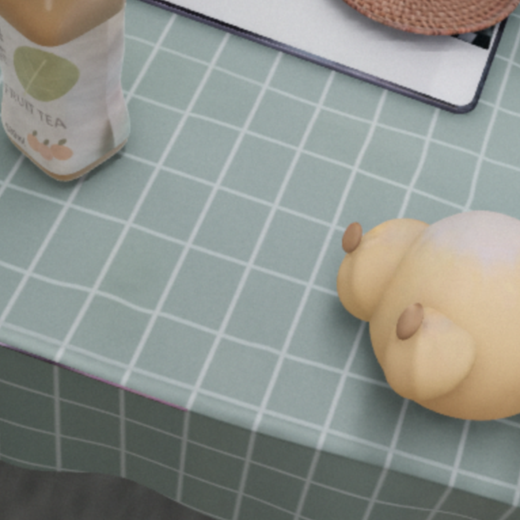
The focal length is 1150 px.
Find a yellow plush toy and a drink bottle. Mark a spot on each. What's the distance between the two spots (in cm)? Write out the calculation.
Yellow plush toy: at (422, 288), depth ≈ 58.9 cm
Drink bottle: at (71, 60), depth ≈ 60.7 cm
Offset across the image ≈ 22.1 cm
Depth offset = 60.7 − 58.9 = 1.8 cm
Distance = √(offset across the image² + depth offset²) = √(22.1² + 1.8²) = 22.2 cm
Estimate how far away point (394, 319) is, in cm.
60.3
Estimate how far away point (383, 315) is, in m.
0.615
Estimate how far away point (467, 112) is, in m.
0.786
